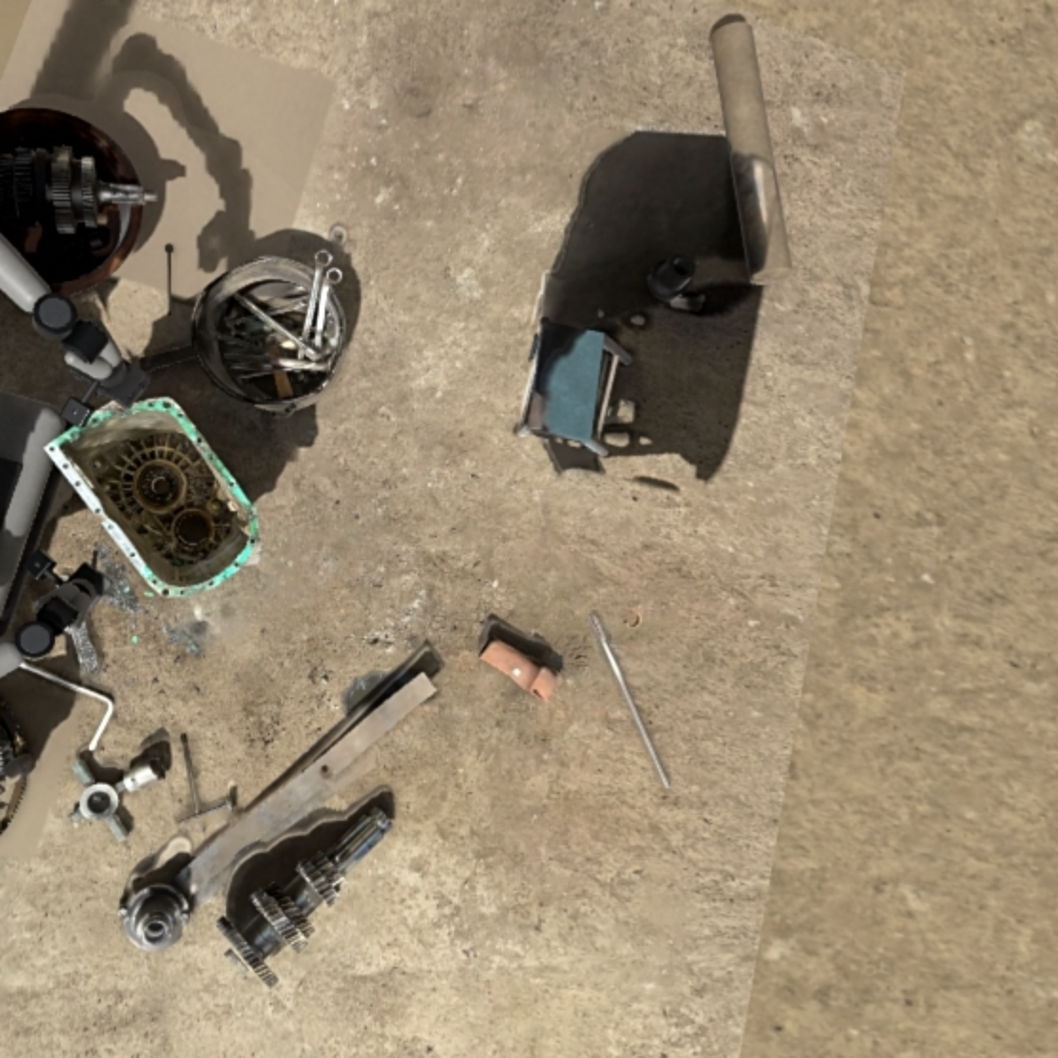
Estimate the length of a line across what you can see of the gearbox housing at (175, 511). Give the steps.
Actual size ≈ 38.2 cm
Edge pixels: (98, 410), (227, 578)
Apparent size = √((227 - 98)² + (578 - 410)²) = 212 px
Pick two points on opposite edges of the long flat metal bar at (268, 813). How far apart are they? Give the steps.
Actual size ≈ 67.5 cm
Edge pixels: (178, 889), (429, 680)
Apparent size = √((429 - 178)² + (889 - 680)²) = 327 px
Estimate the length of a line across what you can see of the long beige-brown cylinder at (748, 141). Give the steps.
Actual size ≈ 69.7 cm
Edge pixels: (729, 23), (772, 282)
Apparent size = √((772 - 729)² + (282 - 23)²) = 263 px
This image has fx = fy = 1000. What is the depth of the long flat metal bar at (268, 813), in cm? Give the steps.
Distance from the camera = focal length × actual size / apparent size = 1000 × 67.5 / 327 = 206.4 cm
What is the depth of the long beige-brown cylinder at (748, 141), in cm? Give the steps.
Distance from the camera = focal length × actual size / apparent size = 1000 × 69.7 / 263 = 265.0 cm
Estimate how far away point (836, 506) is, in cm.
254.4
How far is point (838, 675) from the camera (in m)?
2.471
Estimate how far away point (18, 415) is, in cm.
198.4
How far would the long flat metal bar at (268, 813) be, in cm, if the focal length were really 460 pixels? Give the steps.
Distance from the camera = focal length × actual size / apparent size = 460 × 67.5 / 327 = 95.0 cm
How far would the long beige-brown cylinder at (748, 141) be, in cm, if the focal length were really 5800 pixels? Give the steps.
Distance from the camera = focal length × actual size / apparent size = 5800 × 69.7 / 263 = 1537.1 cm
